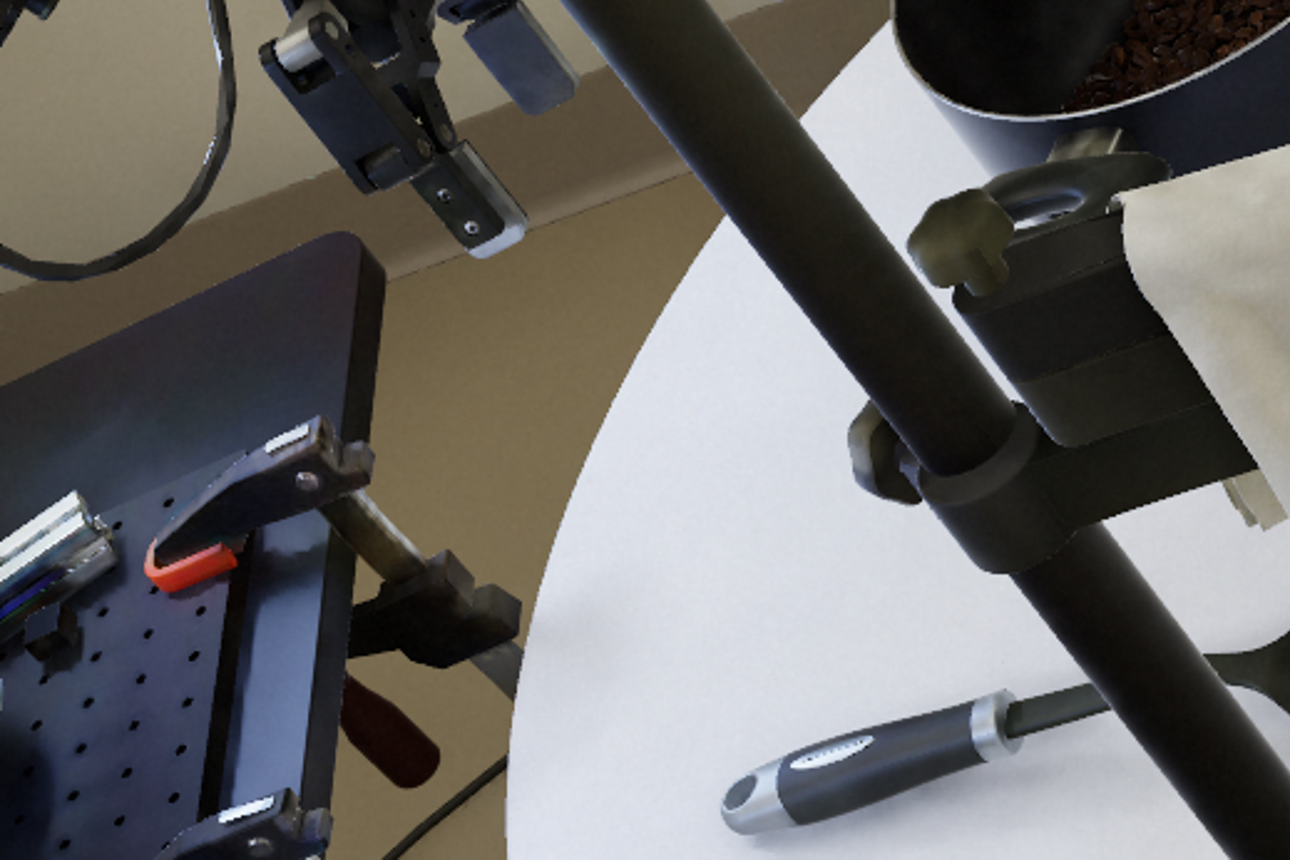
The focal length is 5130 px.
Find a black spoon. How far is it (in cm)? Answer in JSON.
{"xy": [811, 789], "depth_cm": 182.5}
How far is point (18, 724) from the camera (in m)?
2.038
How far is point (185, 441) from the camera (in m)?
2.140
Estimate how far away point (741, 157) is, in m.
1.219
